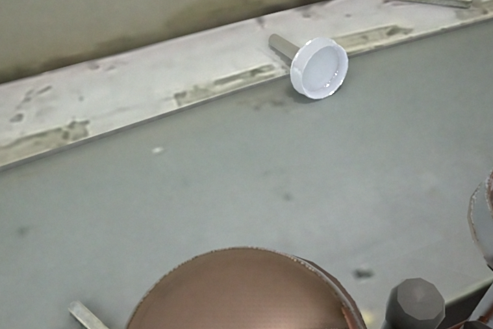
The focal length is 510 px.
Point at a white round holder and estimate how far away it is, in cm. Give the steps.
Pixel: (311, 65)
Opposite edges: (305, 95), (309, 41)
Span in the image = √((309 − 305)² + (95 − 41)²) = 54 px
True span ≈ 4.7 cm
Distance = focal length × true span ÷ span in the image = 510 × 4.7 ÷ 54 = 44.4 cm
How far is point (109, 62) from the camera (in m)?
0.490
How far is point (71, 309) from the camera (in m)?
0.319
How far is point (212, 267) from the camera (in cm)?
10.7
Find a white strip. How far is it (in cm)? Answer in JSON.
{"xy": [124, 90], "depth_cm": 46.3}
